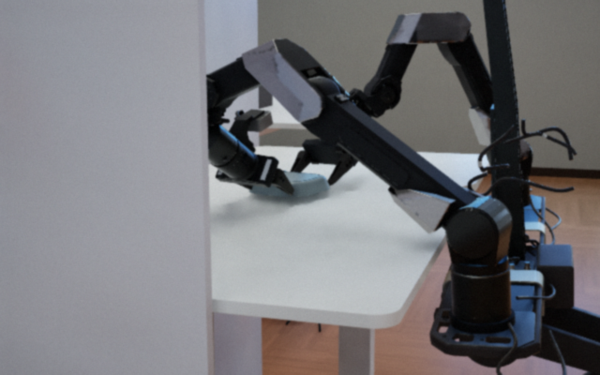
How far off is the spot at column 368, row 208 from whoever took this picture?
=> It's 1378 mm away.
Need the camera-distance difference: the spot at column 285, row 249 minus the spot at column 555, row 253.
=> About -268 mm.
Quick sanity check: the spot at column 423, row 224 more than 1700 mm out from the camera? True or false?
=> false
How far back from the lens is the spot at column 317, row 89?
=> Its depth is about 1162 mm.
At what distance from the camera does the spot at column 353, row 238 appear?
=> I'd estimate 1179 mm.
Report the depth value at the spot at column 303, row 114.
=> Approximately 1172 mm.
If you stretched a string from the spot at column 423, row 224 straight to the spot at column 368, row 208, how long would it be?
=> They're about 265 mm apart.
